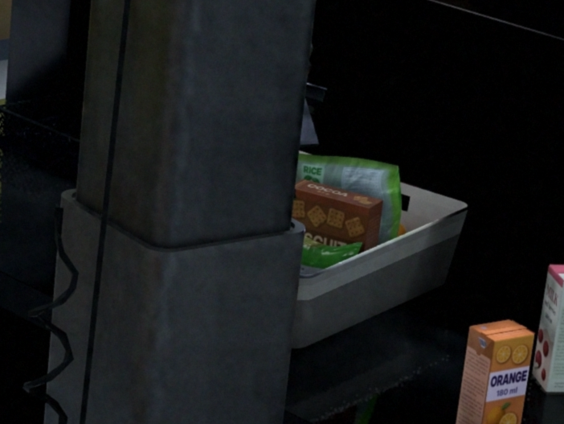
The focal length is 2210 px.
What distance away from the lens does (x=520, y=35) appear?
8.803 feet

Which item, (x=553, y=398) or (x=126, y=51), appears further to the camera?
(x=553, y=398)

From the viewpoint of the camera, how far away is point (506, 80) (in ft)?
8.888

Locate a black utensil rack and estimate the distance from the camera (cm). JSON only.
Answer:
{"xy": [51, 143], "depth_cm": 277.5}

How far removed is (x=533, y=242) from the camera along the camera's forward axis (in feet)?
8.704

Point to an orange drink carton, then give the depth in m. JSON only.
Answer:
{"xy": [499, 370], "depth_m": 2.041}

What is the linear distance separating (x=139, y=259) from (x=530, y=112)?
1.088 m

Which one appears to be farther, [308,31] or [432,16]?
[432,16]

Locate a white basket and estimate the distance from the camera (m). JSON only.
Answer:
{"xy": [359, 288], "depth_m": 2.320}

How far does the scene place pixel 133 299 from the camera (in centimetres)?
171.1

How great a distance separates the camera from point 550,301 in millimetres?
2217

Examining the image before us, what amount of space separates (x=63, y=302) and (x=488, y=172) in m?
1.134

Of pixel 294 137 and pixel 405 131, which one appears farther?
pixel 405 131

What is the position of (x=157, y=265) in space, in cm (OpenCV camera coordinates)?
(-9.5, 4.1, 168.8)

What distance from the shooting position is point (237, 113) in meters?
1.691

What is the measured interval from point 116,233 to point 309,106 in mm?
616

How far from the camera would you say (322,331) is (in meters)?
2.290

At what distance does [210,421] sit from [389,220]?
63.2cm

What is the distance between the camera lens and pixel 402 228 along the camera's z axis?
2.499 m

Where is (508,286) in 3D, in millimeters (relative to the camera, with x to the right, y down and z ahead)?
(257, 84, 2504)
